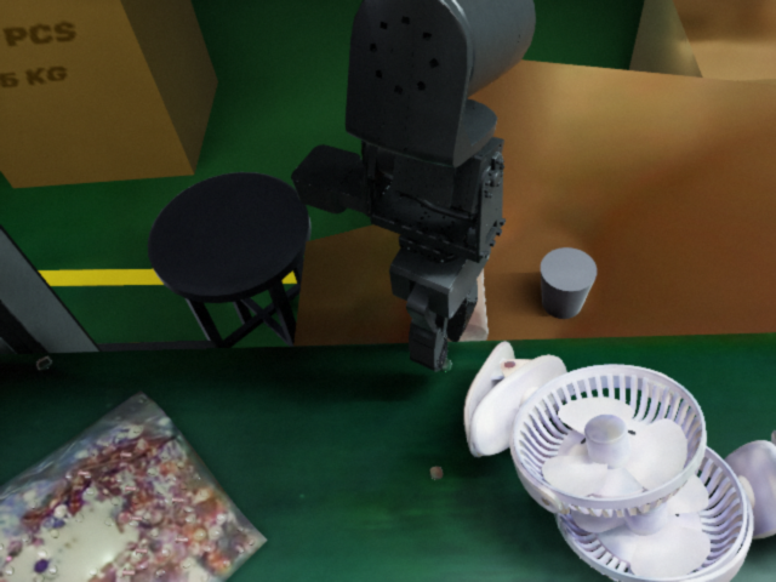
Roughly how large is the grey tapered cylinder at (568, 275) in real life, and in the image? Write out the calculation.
Actual span ≈ 9.5 cm
Edge pixels: (568, 247), (568, 318)
Span in the image = 318 - 247 = 71 px
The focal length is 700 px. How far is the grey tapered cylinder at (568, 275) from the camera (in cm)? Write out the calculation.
Distance from the camera = focal length * actual span / span in the image = 700 * 9.5 / 71 = 93.7 cm
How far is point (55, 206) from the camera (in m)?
2.013
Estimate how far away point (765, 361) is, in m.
0.700
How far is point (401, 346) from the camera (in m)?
0.747
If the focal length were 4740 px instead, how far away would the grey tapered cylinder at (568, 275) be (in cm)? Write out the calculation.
Distance from the camera = focal length * actual span / span in the image = 4740 * 9.5 / 71 = 634.2 cm
